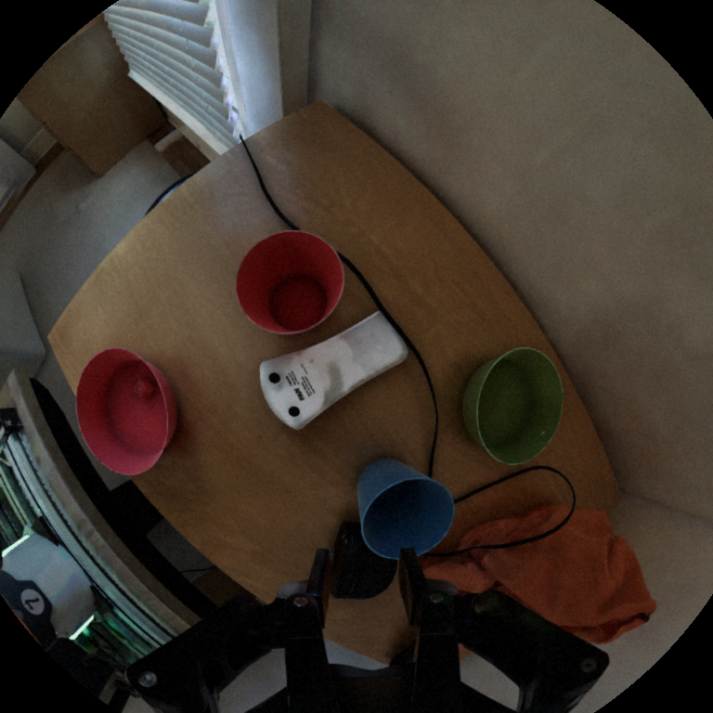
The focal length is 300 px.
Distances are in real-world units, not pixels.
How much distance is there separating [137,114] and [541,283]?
1715 mm

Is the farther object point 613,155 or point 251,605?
point 613,155

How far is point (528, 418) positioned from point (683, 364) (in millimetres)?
200

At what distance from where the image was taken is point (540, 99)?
0.135m

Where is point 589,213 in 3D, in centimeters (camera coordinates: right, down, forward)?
(20.6, -12.6, 18.1)

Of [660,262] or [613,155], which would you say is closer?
[613,155]

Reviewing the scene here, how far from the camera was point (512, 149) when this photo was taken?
0.198m

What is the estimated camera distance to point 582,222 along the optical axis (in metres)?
0.195

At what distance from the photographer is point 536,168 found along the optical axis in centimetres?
19.4

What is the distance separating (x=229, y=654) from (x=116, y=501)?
47.7cm

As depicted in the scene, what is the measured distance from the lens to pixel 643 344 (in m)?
0.209

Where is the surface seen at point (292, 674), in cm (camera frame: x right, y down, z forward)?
(-1.6, 8.2, 4.3)

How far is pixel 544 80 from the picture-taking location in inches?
4.64

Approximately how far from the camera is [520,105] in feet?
0.503

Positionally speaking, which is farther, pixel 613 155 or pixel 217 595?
pixel 217 595

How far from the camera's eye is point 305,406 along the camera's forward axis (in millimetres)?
235

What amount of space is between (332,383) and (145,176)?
1.466 m
